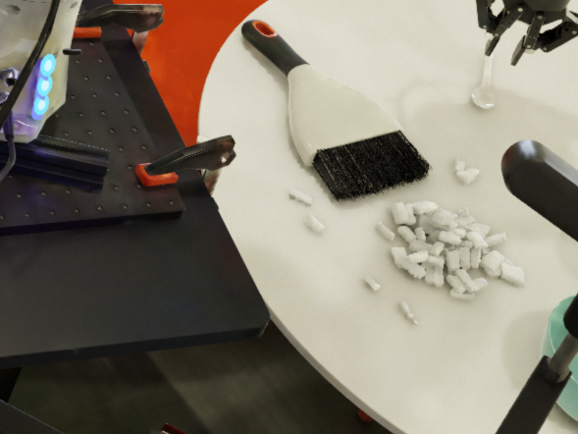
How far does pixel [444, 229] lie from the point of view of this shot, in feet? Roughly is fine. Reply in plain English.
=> From the look of it, pixel [444, 229] is 7 feet from the camera.
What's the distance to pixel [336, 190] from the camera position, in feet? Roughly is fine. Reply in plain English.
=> The image puts pixel [336, 190] at a depth of 7 feet.
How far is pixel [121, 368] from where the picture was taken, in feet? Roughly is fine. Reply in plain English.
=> Seen from the camera, pixel [121, 368] lies at a depth of 9 feet.
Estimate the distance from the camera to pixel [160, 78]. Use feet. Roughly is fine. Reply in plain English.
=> The estimated depth of pixel [160, 78] from the camera is 9 feet.
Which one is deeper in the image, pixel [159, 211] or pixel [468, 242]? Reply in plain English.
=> Seen from the camera, of pixel [468, 242] and pixel [159, 211] the further one is pixel [468, 242].
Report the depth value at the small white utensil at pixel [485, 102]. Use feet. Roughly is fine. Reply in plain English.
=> Along the camera's viewing axis, the small white utensil at pixel [485, 102] is 8 feet out.
